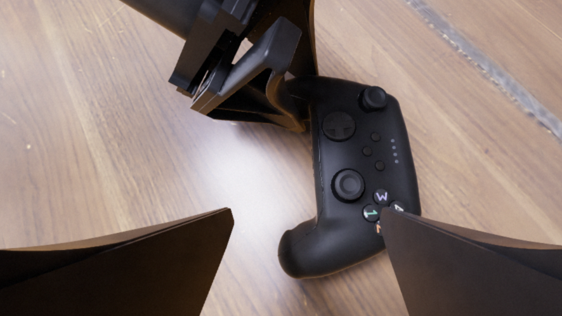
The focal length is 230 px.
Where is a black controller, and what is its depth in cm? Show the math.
Pixel: (377, 177)
Edges: (348, 267), (356, 81)
Size in the image = sqrt((356 - 348)^2 + (267 - 81)^2) = 186 px
Actual size ≈ 13.1 cm
Depth = focal length * actual size / size in the image = 230 * 13.1 / 186 = 16.2 cm
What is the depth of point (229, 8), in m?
0.082
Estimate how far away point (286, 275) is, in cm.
17.7
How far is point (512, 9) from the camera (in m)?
0.267
